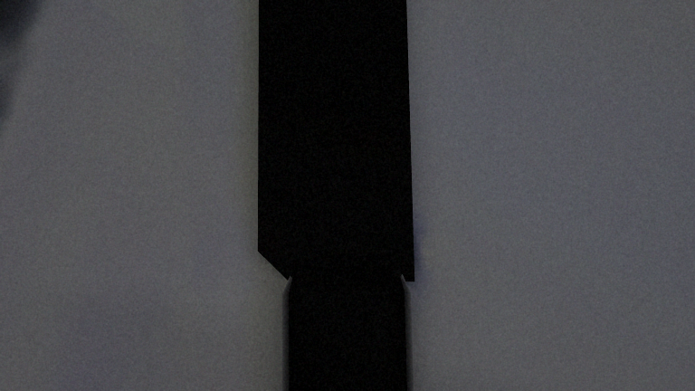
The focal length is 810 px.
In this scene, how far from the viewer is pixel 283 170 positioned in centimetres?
12.7

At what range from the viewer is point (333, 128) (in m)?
0.128

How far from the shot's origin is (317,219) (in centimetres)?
12.6

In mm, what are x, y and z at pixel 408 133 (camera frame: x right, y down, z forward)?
(10, -10, 128)

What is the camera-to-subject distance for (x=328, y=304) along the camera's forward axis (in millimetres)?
115

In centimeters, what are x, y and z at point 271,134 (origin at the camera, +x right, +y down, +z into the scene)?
(-1.2, -1.0, 12.8)

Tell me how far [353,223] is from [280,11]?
3.7 centimetres

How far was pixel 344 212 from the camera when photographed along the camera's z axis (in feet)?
0.413

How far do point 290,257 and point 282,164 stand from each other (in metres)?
0.015

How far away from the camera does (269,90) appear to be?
0.129 m

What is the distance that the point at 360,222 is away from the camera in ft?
0.412

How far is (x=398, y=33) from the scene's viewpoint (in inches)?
5.15

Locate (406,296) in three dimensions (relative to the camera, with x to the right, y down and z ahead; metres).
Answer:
(0.009, 0.015, 0.118)

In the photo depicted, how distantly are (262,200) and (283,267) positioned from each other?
0.011 metres

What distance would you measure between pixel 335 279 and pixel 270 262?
13 mm

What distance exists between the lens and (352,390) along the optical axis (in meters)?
0.113

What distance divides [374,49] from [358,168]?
0.020m

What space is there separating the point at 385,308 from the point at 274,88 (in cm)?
4.0
